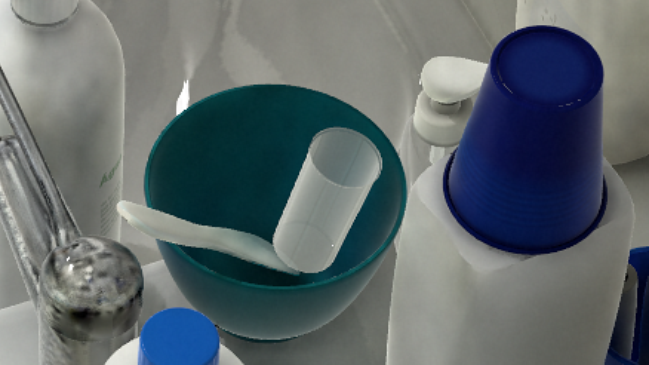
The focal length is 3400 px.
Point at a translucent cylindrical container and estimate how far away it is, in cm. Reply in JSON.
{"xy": [322, 192], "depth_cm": 159.7}
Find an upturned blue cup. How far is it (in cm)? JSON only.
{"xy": [551, 85], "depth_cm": 140.3}
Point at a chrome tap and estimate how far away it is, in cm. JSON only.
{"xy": [92, 291], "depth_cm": 153.3}
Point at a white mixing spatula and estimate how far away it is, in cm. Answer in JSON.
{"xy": [185, 235], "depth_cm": 152.9}
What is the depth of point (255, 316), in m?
1.584
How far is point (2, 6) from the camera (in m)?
1.673
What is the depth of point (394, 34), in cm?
177.7
